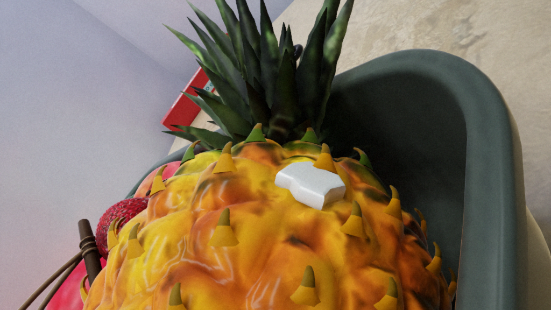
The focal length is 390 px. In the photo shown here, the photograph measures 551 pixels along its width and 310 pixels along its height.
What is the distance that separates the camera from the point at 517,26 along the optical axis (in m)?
0.189

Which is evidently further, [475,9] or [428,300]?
[475,9]

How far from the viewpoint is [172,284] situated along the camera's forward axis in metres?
0.075

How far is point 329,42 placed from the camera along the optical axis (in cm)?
14.2

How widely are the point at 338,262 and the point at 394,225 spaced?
0.066 ft

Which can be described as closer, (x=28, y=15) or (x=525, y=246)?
(x=525, y=246)

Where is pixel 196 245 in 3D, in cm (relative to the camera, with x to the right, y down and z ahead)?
(-1.6, 1.9, 8.1)

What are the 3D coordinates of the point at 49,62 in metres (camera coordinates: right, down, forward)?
(-0.343, -0.141, 0.597)

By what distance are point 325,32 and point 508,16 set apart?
0.109 meters

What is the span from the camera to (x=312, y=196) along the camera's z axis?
86 mm

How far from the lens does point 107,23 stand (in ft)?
2.352

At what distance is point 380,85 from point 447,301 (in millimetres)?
72

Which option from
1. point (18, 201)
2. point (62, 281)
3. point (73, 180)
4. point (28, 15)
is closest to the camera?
point (62, 281)

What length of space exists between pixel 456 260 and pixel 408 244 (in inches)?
2.20

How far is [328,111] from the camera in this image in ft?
0.540

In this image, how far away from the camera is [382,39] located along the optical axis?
0.291m

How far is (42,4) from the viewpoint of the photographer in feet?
2.115
